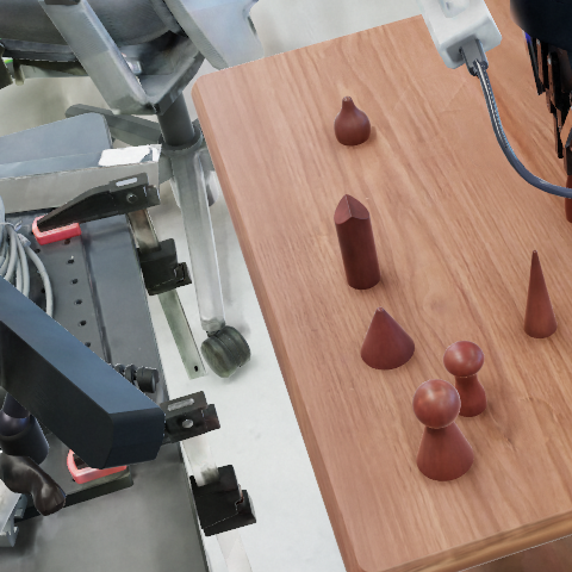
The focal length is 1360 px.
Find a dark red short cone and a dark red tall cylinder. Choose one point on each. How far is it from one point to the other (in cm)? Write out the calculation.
Dark red short cone: at (395, 352), depth ≈ 97.5 cm
Dark red tall cylinder: at (352, 227), depth ≈ 99.6 cm
Gap in the image plane ≈ 9.6 cm
Depth gap = 99.6 − 97.5 = 2.1 cm
Straight-line distance = √(gap in the image plane² + depth gap²) = √(9.6² + 2.1²) = 9.8 cm
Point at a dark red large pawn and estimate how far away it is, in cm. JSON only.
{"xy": [431, 399], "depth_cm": 86.0}
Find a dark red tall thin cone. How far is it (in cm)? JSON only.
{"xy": [542, 323], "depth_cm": 97.3}
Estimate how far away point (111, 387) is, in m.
0.641
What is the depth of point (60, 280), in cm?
110.0
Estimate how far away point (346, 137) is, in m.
1.164
